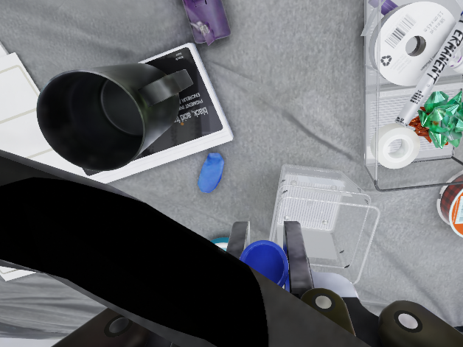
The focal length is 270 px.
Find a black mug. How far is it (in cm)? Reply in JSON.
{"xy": [92, 134], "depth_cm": 24.9}
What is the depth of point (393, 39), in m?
0.27
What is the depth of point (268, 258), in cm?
8.6
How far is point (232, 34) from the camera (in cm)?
29.8
